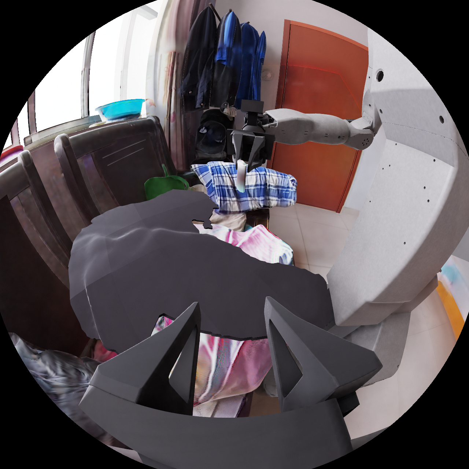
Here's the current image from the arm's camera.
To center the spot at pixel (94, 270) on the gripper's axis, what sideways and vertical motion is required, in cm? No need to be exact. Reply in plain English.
It's 22 centimeters left and 4 centimeters down.
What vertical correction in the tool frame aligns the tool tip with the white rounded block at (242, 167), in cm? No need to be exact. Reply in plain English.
Moving 9 centimeters up aligns it.
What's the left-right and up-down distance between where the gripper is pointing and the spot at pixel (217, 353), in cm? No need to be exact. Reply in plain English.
It needs 2 centimeters left and 15 centimeters down.
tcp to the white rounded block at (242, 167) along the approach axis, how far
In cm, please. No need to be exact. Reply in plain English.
22 centimeters or so.
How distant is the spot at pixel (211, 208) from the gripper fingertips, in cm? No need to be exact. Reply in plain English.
That's about 30 centimeters.
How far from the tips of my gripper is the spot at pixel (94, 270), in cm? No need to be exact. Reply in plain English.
The gap is 24 centimeters.
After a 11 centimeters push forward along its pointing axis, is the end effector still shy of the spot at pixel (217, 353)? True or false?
False.
